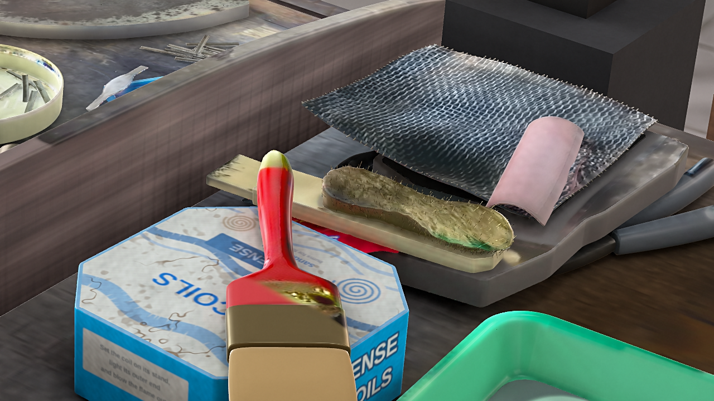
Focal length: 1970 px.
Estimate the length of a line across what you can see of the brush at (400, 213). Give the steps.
Actual size ≈ 3.3 cm
Opposite edges: (391, 248), (408, 187)
Size in the image = √((408 - 391)² + (248 - 187)²) = 63 px
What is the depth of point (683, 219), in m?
1.015
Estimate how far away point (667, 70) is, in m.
1.361
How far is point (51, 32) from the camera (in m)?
1.223
